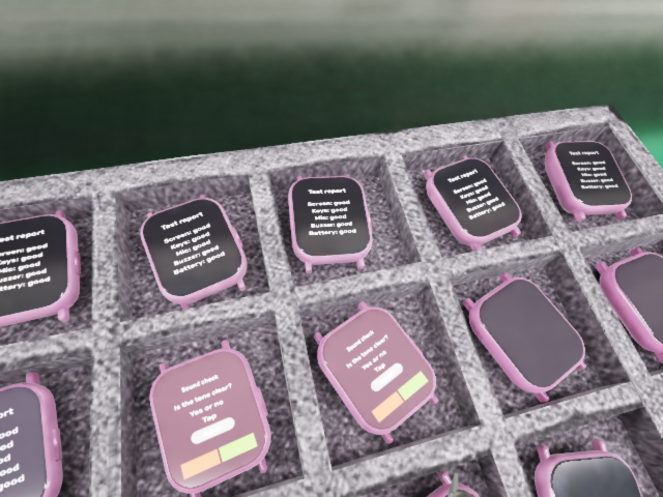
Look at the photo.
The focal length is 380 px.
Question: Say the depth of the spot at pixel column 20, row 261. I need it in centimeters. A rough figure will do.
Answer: 15

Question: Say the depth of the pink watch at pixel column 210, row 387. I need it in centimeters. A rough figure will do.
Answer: 14

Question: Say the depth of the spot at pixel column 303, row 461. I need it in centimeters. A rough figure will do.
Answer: 14

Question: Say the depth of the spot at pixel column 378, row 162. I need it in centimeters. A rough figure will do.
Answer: 20

